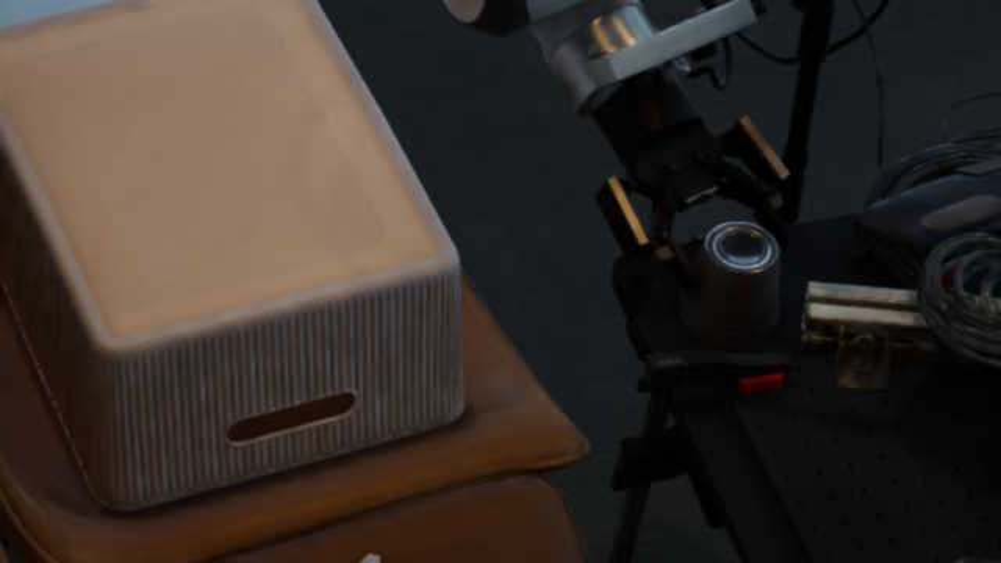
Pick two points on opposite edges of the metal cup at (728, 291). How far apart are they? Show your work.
Actual size ≈ 9.5 cm
Opposite edges: (727, 345), (731, 222)
Size in the image = √((731 - 727)² + (345 - 222)²) = 123 px
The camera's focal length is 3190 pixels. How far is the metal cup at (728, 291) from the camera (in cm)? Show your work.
Distance = focal length · actual size / size in the image = 3190 · 9.5 / 123 = 246.4 cm
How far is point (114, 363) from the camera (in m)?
2.202
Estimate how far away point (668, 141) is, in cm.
247.5
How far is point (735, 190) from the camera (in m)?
2.482
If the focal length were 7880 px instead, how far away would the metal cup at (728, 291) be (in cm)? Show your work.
Distance = focal length · actual size / size in the image = 7880 · 9.5 / 123 = 608.6 cm
